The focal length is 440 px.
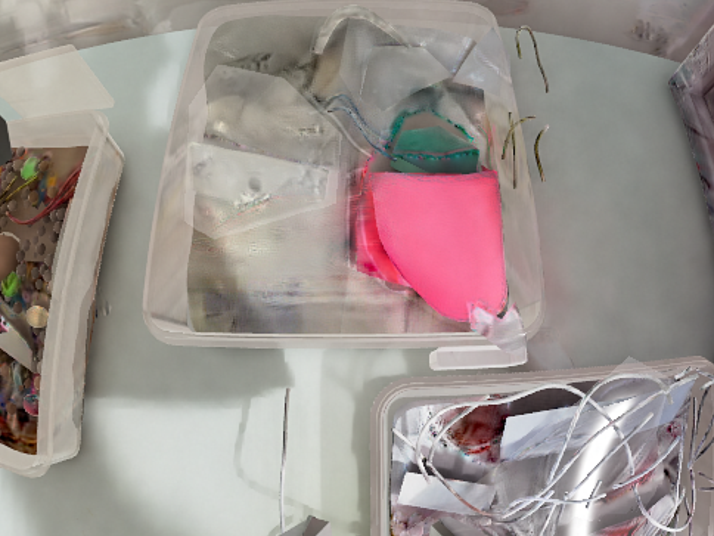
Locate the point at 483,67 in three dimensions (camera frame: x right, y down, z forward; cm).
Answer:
(5.6, -9.0, 17.8)

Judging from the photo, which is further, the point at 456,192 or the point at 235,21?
the point at 235,21

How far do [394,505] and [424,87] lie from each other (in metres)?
0.172

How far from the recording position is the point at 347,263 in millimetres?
173

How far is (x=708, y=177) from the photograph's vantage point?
18.5 centimetres

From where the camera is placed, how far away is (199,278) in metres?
0.176

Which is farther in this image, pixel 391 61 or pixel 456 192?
pixel 391 61

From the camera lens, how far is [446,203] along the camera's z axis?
148 millimetres

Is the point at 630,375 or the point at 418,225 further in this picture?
the point at 418,225

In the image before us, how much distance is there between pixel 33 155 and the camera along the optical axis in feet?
0.597

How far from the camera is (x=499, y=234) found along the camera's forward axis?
149mm

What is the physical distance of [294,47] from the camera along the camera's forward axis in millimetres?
185

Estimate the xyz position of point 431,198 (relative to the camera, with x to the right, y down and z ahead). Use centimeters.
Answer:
(2.5, -2.4, 14.9)

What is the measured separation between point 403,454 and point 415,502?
0.018 meters

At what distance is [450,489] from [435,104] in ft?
0.531

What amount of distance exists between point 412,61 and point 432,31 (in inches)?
1.08

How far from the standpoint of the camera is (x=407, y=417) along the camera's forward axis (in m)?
0.146
